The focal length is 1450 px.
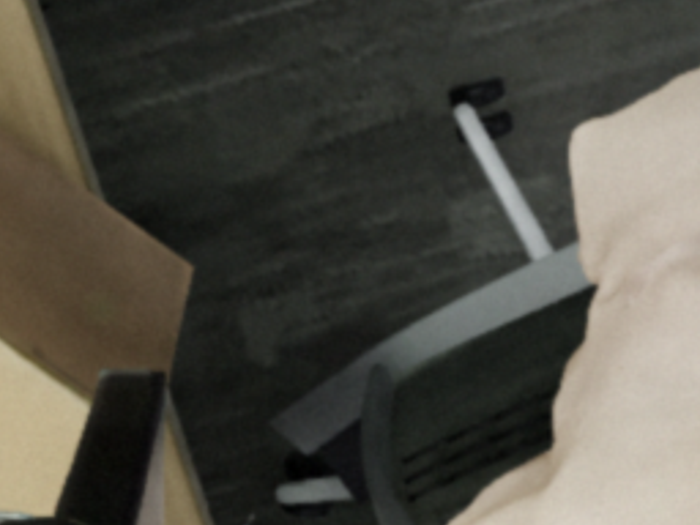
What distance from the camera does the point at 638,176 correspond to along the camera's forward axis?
0.470 metres

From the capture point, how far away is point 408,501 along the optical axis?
0.820 m

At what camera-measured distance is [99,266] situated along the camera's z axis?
577 mm

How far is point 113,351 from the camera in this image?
1.616ft

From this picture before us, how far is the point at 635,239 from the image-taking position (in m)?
0.447

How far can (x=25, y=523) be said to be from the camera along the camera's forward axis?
11.4 cm

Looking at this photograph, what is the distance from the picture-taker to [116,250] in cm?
61.7

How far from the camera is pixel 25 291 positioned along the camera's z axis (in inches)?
19.11
